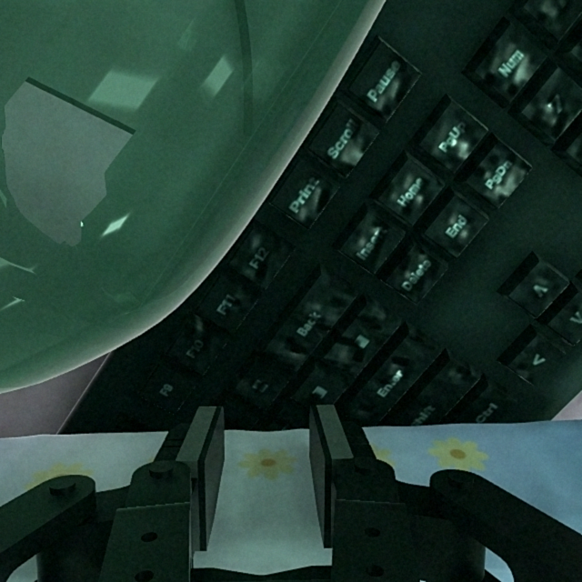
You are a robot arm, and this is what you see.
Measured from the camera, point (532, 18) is 14.5 centimeters away.
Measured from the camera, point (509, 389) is 19.8 centimeters away.
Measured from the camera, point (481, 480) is 10.9 centimeters away.
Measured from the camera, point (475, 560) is 10.4 centimeters away.
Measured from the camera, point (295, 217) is 16.3 centimeters away.
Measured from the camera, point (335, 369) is 19.1 centimeters away.
